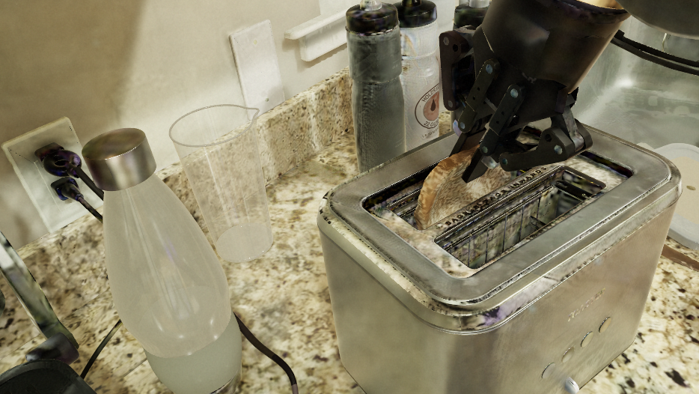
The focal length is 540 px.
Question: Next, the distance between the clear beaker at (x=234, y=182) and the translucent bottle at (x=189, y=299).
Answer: 20.4 cm

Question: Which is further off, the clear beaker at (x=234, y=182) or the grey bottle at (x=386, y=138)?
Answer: The grey bottle

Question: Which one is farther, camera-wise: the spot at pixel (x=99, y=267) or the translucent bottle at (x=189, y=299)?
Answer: The spot at pixel (x=99, y=267)

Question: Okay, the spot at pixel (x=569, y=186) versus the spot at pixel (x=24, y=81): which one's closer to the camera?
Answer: The spot at pixel (x=569, y=186)

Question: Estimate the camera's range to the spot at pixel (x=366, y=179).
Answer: 44.9 cm

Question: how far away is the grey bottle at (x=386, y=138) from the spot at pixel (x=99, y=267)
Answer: 39.8 cm

